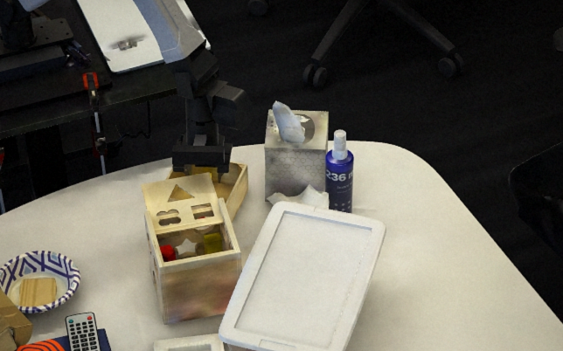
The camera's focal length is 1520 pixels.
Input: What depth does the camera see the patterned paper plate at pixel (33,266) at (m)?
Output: About 2.68 meters
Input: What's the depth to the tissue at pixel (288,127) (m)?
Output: About 2.72 meters
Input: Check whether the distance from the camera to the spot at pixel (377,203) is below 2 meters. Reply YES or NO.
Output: NO
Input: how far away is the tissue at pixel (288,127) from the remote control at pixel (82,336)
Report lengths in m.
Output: About 0.54 meters
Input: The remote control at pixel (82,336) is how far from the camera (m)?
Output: About 2.49 meters
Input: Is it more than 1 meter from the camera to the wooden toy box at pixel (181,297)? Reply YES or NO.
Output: YES
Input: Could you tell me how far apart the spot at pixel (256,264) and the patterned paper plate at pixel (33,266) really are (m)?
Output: About 0.43 meters
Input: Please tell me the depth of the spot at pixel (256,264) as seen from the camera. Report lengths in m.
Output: About 2.53 meters
